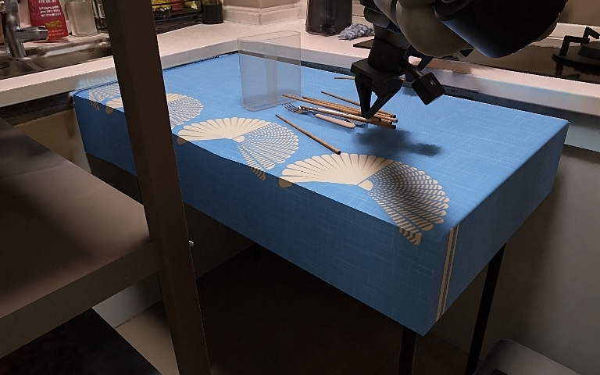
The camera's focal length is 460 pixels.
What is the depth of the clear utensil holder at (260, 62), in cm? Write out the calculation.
True size ≈ 15.6 cm
Edges: (268, 32), (275, 106)
Apparent size = sqrt((275 - 268)^2 + (106 - 32)^2) = 74 px
Depth = focal length * true size / apparent size = 460 * 15.6 / 74 = 97.0 cm
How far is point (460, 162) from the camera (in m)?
0.742
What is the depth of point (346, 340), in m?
1.406
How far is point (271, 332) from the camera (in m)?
1.440
